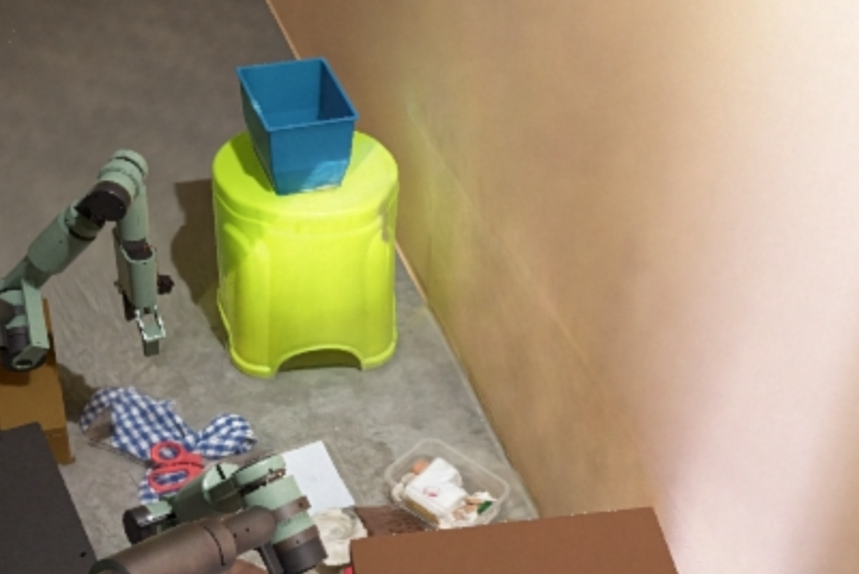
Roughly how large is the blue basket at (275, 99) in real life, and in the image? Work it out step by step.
Actual span ≈ 24.0 cm
Edges: (290, 60), (315, 191)
Span in pixels = √((315 - 290)² + (191 - 60)²) = 133 px
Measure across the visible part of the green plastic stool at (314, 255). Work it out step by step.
Actual span ≈ 31.8 cm
Edges: (217, 255), (394, 255)
Span in pixels = 394 - 217 = 177 px
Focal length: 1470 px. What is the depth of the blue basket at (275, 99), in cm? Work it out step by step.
Depth = focal length · actual span / span in pixels = 1470 · 24.0 / 133 = 265.3 cm
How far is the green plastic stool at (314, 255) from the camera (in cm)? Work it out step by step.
Depth = focal length · actual span / span in pixels = 1470 · 31.8 / 177 = 264.1 cm
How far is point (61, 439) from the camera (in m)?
2.495
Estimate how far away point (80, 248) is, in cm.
217.8
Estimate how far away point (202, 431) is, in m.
2.569
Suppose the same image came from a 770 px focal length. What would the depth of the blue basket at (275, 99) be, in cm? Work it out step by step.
Depth = focal length · actual span / span in pixels = 770 · 24.0 / 133 = 138.9 cm
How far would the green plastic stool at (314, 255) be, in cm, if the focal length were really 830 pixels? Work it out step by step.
Depth = focal length · actual span / span in pixels = 830 · 31.8 / 177 = 149.1 cm
